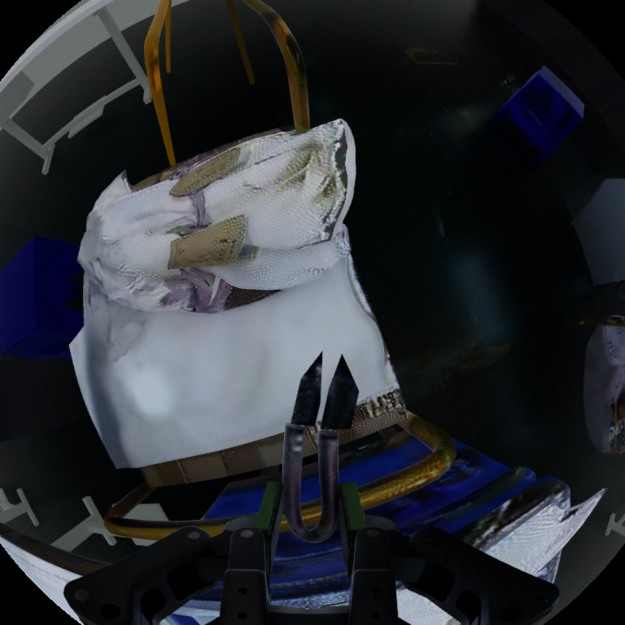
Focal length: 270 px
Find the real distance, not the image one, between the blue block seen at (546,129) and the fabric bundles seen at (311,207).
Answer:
149.3 cm
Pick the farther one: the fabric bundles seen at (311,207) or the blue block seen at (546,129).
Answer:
the blue block
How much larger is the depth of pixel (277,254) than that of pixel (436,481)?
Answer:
10.2 cm
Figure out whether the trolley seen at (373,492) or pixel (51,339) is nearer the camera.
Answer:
the trolley seen at (373,492)
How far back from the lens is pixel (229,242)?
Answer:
29.2 cm
